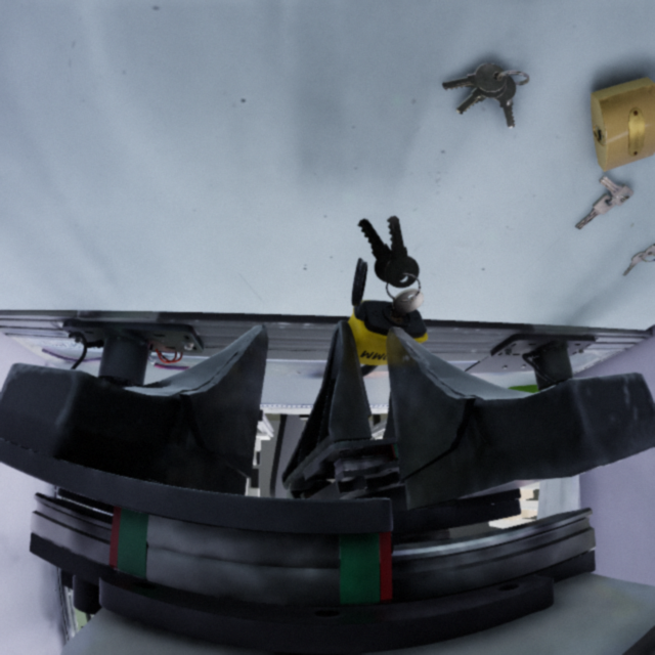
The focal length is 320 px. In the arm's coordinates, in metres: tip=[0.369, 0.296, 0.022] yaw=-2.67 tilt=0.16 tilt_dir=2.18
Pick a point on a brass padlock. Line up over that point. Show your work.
Brass padlock: pixel (618, 111)
Going straight down, the gripper lands at: (324, 185)
Gap right in the picture ≈ 0.153 m
Gap up in the picture ≈ 0.096 m
Picture right, in the arm's axes = (cos(yaw), sin(yaw)) = (cos(-2.67), sin(-2.67)) = (-0.891, -0.454)
Picture up, in the arm's axes = (-sin(yaw), cos(yaw)) = (0.454, -0.891)
Move = gap right × picture right + gap up × picture up = 0.153 × (-0.891, -0.454) + 0.096 × (0.454, -0.891) = (-0.093, -0.155) m
New position = tip + move = (0.369, 0.296) + (-0.093, -0.155) = (0.276, 0.141) m
Length of the move = √((-0.093)² + (-0.155)²) = 0.181 m
Lined up before the move (within 0.02 m)? 0.181 ≥ 0.02, so no
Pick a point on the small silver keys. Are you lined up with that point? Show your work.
Small silver keys: pixel (487, 84)
Going straight down, the gripper lands at: (324, 185)
Gap right in the picture ≈ 0.077 m
Gap up in the picture ≈ 0.080 m
Picture right, in the arm's axes = (cos(yaw), sin(yaw)) = (cos(-2.67), sin(-2.67)) = (-0.891, -0.454)
Picture up, in the arm's axes = (-sin(yaw), cos(yaw)) = (0.454, -0.891)
Move = gap right × picture right + gap up × picture up = 0.077 × (-0.891, -0.454) + 0.080 × (0.454, -0.891) = (-0.032, -0.106) m
New position = tip + move = (0.369, 0.296) + (-0.032, -0.106) = (0.337, 0.190) m
Length of the move = √((-0.032)² + (-0.106)²) = 0.111 m
Lined up (within 0.02 m)? 0.111 ≥ 0.02, so no
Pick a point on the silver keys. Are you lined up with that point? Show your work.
Silver keys: pixel (597, 208)
Going straight down, the gripper lands at: (324, 185)
Gap right in the picture ≈ 0.205 m
Gap up in the picture ≈ 0.013 m, ignoring height (the point only appears below the landing spot because of the viewpoint)
Picture right, in the arm's axes = (cos(yaw), sin(yaw)) = (cos(-2.67), sin(-2.67)) = (-0.891, -0.454)
Picture up, in the arm's axes = (-sin(yaw), cos(yaw)) = (0.454, -0.891)
Move = gap right × picture right + gap up × picture up = 0.205 × (-0.891, -0.454) + 0.013 × (0.454, -0.891) = (-0.177, -0.105) m
New position = tip + move = (0.369, 0.296) + (-0.177, -0.105) = (0.192, 0.191) m
Length of the move = √((-0.177)² + (-0.105)²) = 0.206 m
Lined up (within 0.02 m)? 0.206 ≥ 0.02, so no
